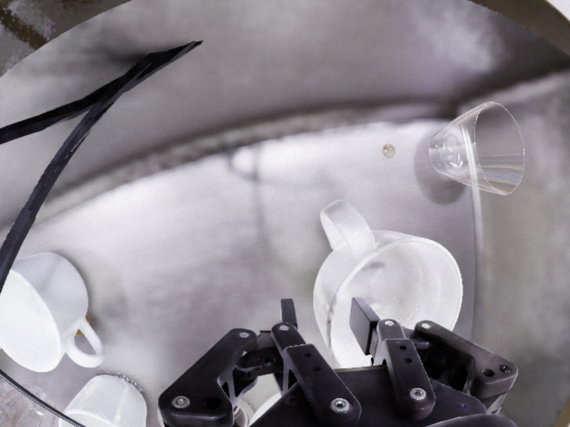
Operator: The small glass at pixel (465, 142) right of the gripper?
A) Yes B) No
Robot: A)
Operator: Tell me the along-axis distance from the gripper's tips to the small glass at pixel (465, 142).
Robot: 8 mm.
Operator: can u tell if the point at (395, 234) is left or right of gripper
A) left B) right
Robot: B)
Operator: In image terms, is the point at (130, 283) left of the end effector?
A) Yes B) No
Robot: A)
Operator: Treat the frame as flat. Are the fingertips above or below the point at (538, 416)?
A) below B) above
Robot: B)
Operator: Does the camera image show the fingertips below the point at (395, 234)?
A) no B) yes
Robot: B)
